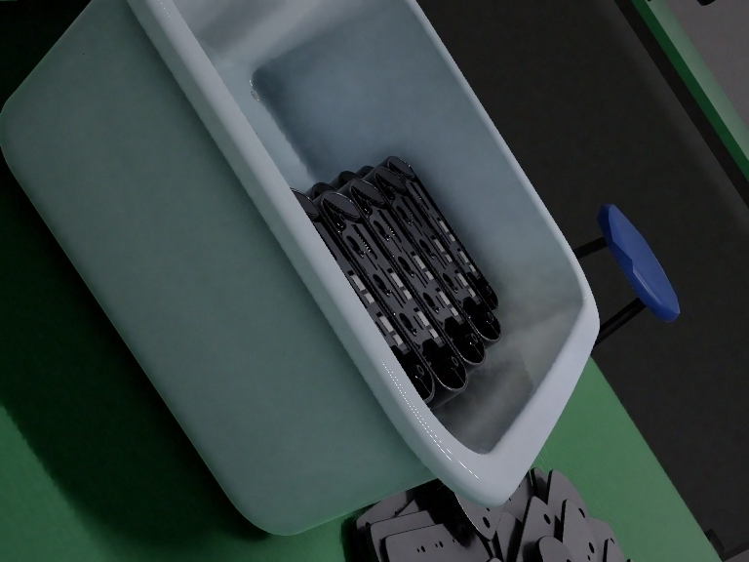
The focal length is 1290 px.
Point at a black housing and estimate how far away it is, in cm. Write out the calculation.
Location: (379, 207)
Endpoints: (350, 180), (482, 365)
Apparent size = √((482 - 350)² + (365 - 180)²) = 227 px
Physical size ≈ 8.6 cm
Distance = focal length × physical size / apparent size = 1290 × 8.6 / 227 = 48.9 cm
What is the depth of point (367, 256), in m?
0.459
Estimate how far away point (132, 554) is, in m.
0.351
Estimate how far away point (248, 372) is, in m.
0.378
